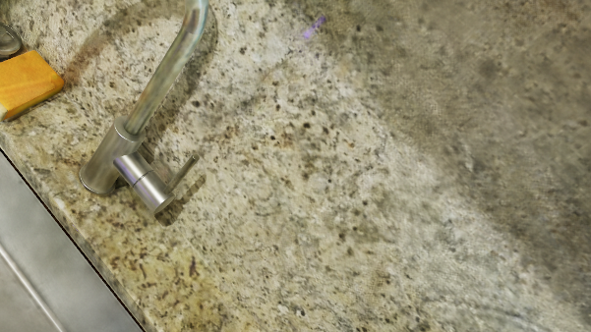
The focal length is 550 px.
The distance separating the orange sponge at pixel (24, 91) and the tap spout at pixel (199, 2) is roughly 31.1 cm.
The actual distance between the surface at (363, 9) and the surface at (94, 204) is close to 40.1 cm.
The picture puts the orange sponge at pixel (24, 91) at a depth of 68.3 cm.
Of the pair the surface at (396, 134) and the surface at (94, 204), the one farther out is the surface at (94, 204).
